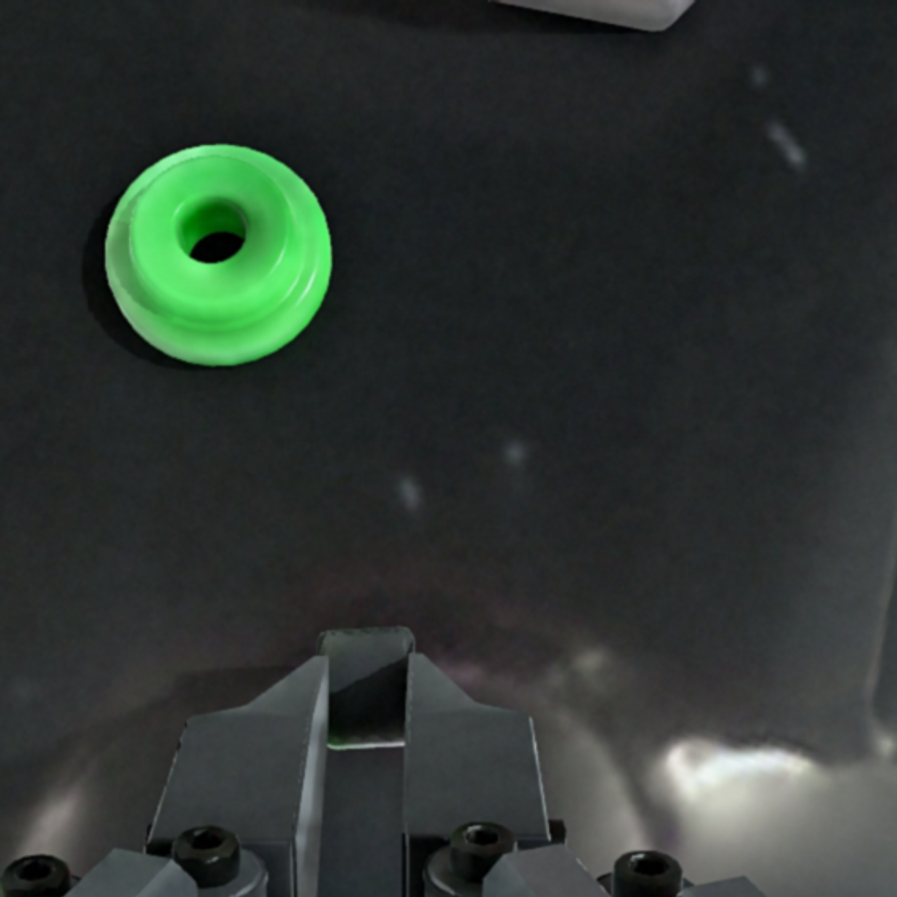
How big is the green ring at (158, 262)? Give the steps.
Real size ≈ 3.3 cm
Opposite edges: (105, 255), (330, 255)
Apparent size = 330 - 105 = 225 px
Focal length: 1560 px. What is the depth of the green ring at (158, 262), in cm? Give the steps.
Depth = focal length · real size / apparent size = 1560 · 3.3 / 225 = 22.9 cm
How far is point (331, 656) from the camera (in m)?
0.189
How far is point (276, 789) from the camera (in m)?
0.140
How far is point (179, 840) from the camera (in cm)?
12.3
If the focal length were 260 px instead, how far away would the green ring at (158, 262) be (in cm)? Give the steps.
Depth = focal length · real size / apparent size = 260 · 3.3 / 225 = 3.8 cm
